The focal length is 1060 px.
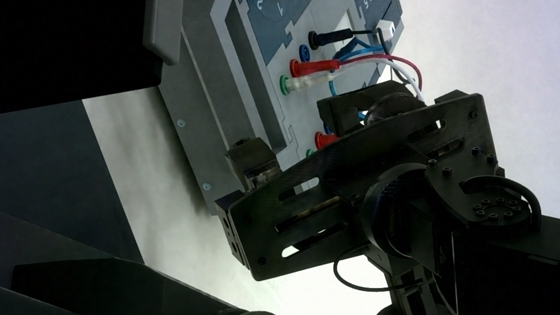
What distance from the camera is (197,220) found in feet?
2.437

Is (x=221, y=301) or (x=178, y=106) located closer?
(x=221, y=301)

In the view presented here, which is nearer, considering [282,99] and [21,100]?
[21,100]

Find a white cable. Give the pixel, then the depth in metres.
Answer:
(414, 86), 0.665 metres

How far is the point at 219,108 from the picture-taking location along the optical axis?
25.31 inches

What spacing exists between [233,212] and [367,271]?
0.553 m

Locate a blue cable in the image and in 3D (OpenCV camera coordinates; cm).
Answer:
[354,53], at (5.0, -7.0, 71.6)

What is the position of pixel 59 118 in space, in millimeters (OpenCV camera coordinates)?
(-90, -16, 431)

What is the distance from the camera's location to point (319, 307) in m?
0.924

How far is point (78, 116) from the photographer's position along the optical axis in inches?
17.43

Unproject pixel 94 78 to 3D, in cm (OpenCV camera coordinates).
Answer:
(-5.2, -2.2, 29.8)

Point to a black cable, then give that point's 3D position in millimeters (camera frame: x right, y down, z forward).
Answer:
(359, 32), at (55, -87, 735)

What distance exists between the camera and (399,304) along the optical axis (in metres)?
0.537

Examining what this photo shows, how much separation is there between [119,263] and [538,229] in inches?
6.67

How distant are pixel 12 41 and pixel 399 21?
2.190ft

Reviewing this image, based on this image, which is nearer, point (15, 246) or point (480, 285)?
point (15, 246)

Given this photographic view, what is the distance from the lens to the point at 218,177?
2.356 ft

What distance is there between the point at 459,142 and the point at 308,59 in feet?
0.636

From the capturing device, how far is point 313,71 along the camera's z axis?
70.6 cm

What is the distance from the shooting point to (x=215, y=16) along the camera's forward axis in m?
0.616
